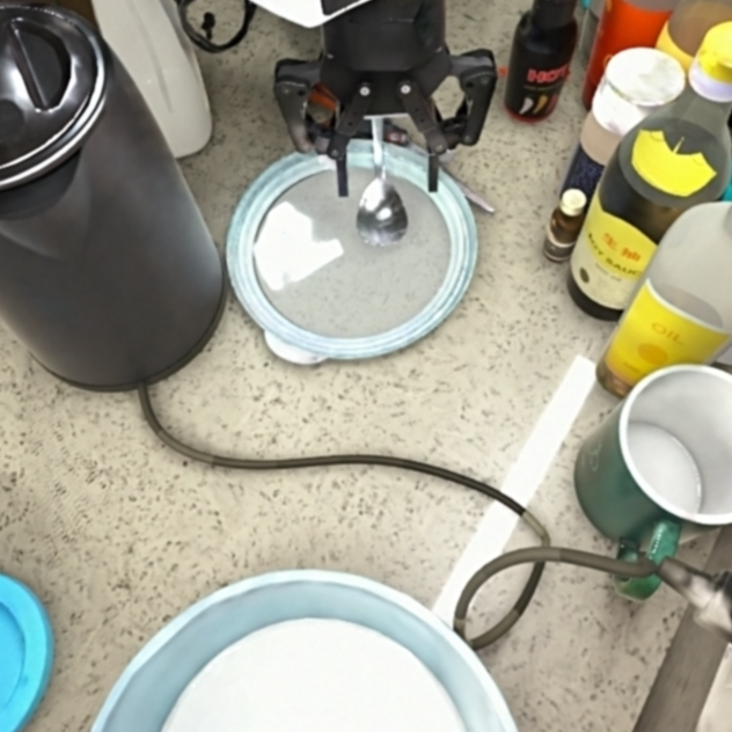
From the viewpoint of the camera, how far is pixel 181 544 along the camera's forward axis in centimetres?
54.3

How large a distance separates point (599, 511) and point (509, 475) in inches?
2.56

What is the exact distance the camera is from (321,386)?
581 mm

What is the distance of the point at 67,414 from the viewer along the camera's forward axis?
0.578m

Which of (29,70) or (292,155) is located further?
(292,155)

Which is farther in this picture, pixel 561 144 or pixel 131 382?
pixel 561 144

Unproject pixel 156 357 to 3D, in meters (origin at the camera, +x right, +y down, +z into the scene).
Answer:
(-0.142, -0.007, 0.551)

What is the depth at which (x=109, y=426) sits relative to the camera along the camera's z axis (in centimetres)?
57.4

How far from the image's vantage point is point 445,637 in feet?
1.401

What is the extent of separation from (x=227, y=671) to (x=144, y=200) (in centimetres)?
26.7

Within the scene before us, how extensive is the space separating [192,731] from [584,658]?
23.3cm

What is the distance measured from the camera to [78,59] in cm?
39.0

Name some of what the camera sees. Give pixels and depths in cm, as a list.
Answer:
- black kettle (55,222): 37.8 cm
- light blue bowl (250,608): 45.9 cm
- green mug (705,449): 52.8 cm
- silver spoon (373,232): 61.7 cm

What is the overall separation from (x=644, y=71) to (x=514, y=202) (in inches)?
6.07

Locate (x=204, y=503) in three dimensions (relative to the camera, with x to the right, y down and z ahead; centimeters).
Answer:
(-10.8, 9.0, 55.3)

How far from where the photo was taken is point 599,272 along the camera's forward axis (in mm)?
537

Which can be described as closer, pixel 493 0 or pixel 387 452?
pixel 387 452

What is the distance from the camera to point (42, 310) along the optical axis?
46.3 cm
